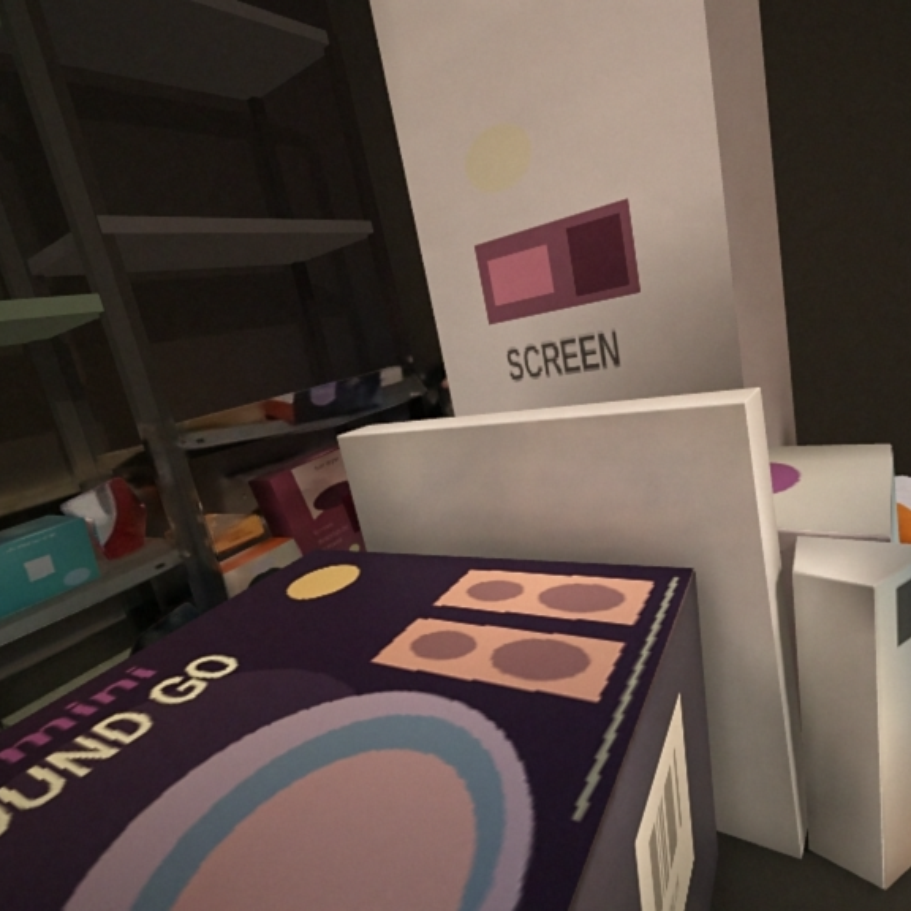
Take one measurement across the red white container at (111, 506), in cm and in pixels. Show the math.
True span ≈ 14.7 cm
Edges: (93, 488), (125, 553)
Apparent span = √((125 − 93)² + (553 − 488)²) = 72 px
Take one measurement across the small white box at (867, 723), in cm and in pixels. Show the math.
True span ≈ 8.5 cm
Edges: (867, 540), (867, 880)
Apparent span = 880 − 540 = 340 px
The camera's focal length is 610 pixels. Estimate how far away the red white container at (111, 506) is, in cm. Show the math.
Depth = focal length × true span / apparent span = 610 × 14.7 / 72 = 124.5 cm
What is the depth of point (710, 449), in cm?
14.4
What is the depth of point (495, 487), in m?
0.187
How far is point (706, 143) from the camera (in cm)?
30.6
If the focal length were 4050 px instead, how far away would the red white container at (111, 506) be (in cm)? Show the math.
Depth = focal length × true span / apparent span = 4050 × 14.7 / 72 = 826.9 cm
